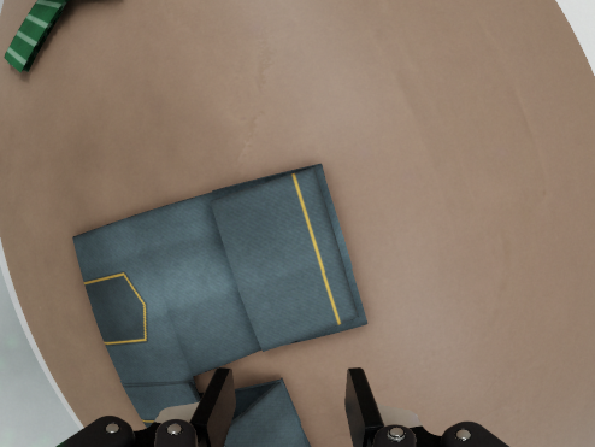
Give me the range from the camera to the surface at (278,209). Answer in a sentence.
From the look of it, the surface at (278,209) is 21.0 centimetres from the camera.
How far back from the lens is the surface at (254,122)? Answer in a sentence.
The depth of the surface at (254,122) is 22.0 centimetres.
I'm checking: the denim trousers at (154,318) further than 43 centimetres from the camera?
no
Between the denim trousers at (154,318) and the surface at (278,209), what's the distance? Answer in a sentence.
The surface at (278,209) lies at a distance from the denim trousers at (154,318) of about 14.4 centimetres.
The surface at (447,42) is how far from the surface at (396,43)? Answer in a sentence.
The estimated distance from the surface at (447,42) to the surface at (396,43) is 5.5 centimetres.
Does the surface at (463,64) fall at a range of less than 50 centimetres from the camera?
yes
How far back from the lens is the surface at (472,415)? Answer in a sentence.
The estimated depth of the surface at (472,415) from the camera is 23.3 centimetres.
